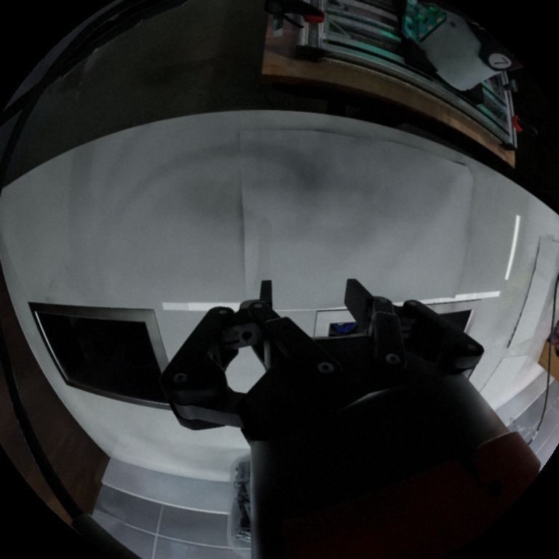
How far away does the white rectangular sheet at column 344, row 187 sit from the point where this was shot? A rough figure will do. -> about 19 cm
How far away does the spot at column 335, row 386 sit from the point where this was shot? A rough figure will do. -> about 7 cm
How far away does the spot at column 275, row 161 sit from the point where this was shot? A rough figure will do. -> about 18 cm
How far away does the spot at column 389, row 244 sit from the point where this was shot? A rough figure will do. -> about 21 cm
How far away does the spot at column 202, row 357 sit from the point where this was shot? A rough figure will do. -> about 8 cm
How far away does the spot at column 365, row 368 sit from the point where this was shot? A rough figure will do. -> about 7 cm
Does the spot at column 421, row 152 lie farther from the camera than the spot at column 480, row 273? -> no
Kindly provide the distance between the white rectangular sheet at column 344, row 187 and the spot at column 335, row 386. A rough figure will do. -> about 18 cm
